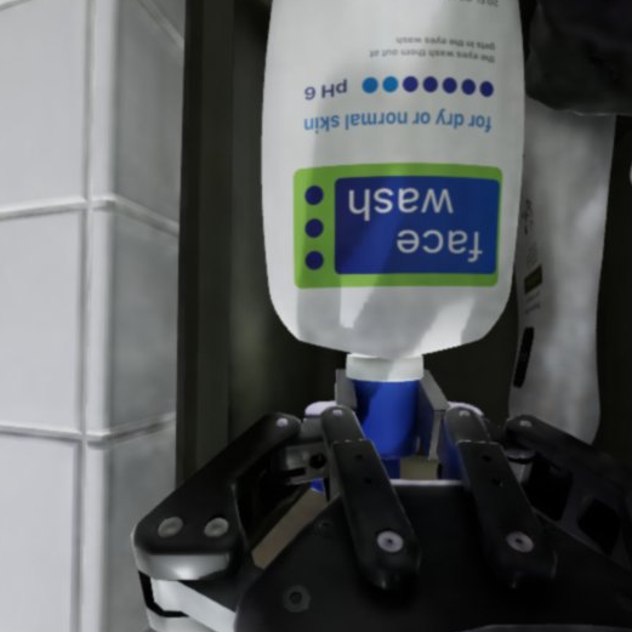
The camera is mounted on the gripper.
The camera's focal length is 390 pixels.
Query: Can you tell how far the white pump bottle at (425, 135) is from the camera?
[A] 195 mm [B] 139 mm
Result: [B] 139 mm
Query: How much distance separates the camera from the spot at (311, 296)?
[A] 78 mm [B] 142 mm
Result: [B] 142 mm
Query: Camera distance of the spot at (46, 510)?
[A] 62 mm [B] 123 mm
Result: [B] 123 mm
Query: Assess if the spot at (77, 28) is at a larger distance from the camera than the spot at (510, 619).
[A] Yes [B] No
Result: [A] Yes
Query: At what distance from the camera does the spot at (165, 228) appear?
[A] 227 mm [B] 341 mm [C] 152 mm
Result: [C] 152 mm
